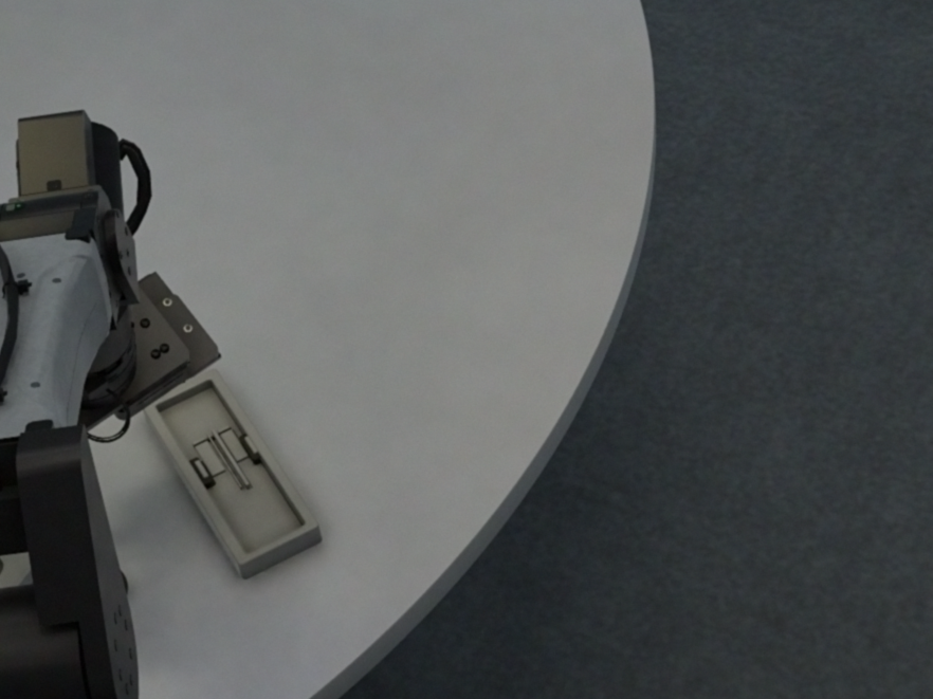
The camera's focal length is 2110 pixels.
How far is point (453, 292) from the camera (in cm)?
148.1
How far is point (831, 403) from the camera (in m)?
2.261
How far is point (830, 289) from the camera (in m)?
2.372
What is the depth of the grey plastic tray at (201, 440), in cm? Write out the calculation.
True span ≈ 6.0 cm
Opposite edges: (193, 498), (270, 451)
Apparent span = √((270 - 193)² + (498 - 451)²) = 90 px
Depth = focal length · true span / apparent span = 2110 · 6.0 / 90 = 140.7 cm
